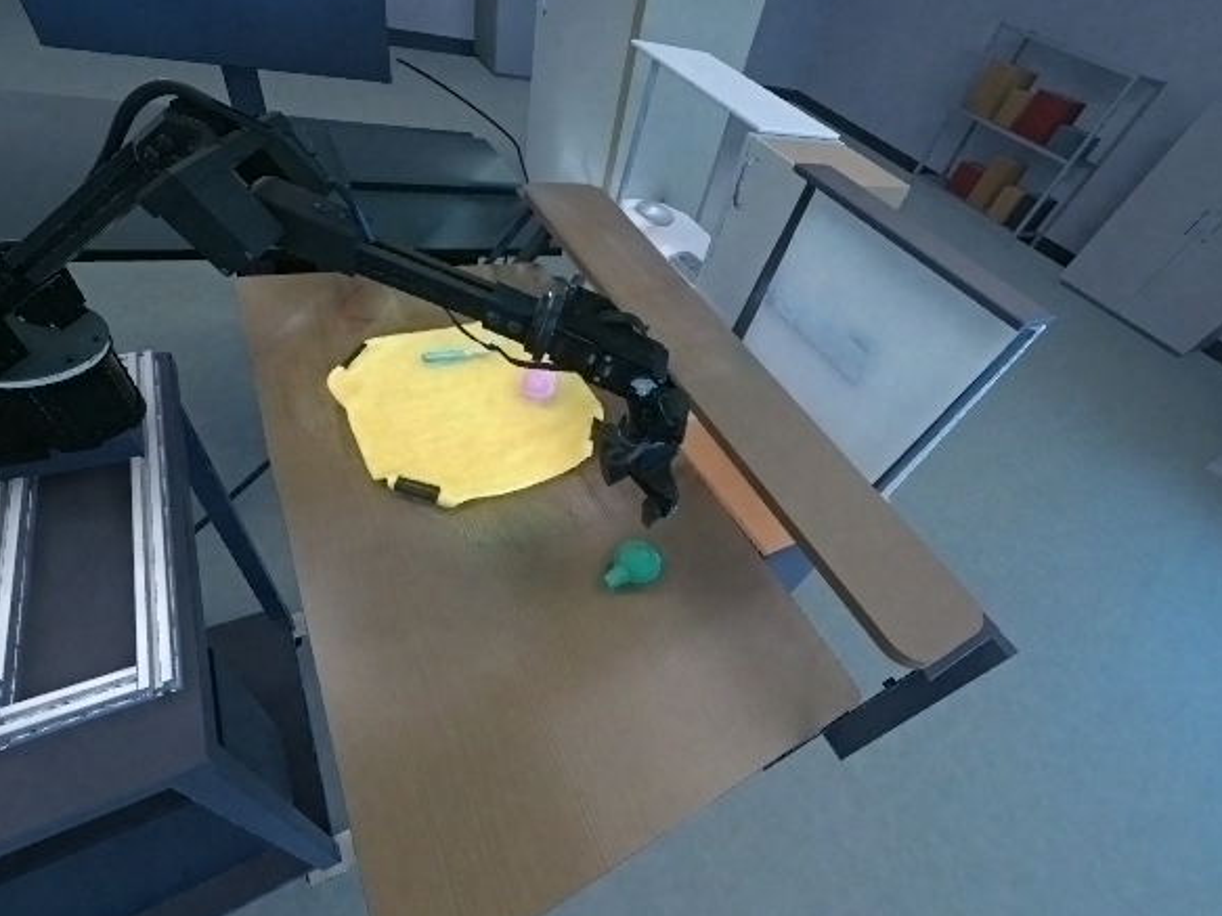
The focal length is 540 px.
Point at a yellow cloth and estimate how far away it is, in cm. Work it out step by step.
Position in the image: (386, 382)
Endpoints: (330, 373), (574, 465)
Size in the image = √((574 − 330)² + (465 − 373)²) = 261 px
Actual size ≈ 29.9 cm
Distance from the camera = focal length × actual size ÷ size in the image = 540 × 29.9 ÷ 261 = 61.9 cm
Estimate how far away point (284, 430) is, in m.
0.568
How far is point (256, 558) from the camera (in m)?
0.852
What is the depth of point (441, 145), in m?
1.261
